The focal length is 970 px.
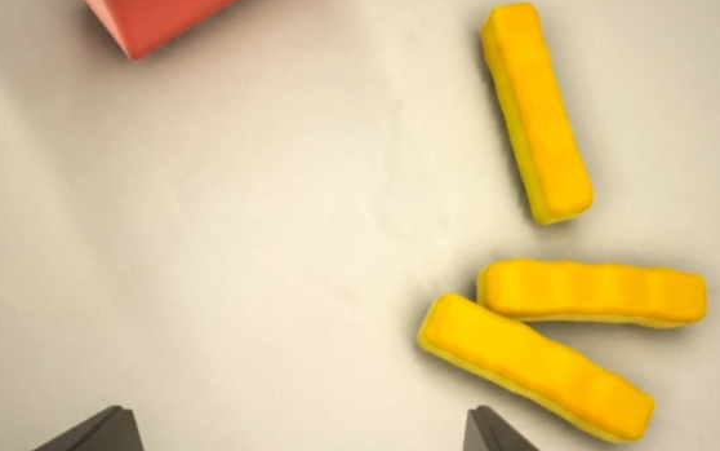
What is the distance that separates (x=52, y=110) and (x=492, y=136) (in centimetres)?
10.2

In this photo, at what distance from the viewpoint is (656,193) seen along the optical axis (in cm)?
23.6

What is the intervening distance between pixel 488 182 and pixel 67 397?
0.11 meters

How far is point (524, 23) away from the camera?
22.8 cm

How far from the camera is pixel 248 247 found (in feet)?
0.72

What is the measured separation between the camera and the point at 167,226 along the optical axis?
0.22 metres

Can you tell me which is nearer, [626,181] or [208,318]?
[208,318]

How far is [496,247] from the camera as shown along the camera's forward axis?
0.746ft

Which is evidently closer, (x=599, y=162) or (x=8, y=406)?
(x=8, y=406)

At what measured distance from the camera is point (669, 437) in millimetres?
223

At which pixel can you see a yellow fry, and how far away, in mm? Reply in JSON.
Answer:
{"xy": [533, 98], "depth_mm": 223}

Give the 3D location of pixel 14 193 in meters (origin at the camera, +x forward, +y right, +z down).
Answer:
(0.215, -0.076, -0.007)

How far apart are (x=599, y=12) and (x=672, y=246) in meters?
0.06

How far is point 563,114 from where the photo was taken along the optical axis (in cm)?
22.4

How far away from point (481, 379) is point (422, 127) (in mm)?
61

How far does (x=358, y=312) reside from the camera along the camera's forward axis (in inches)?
8.63

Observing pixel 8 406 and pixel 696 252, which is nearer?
pixel 8 406

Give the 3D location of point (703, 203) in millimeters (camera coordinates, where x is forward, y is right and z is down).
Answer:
(237, 84, -5)
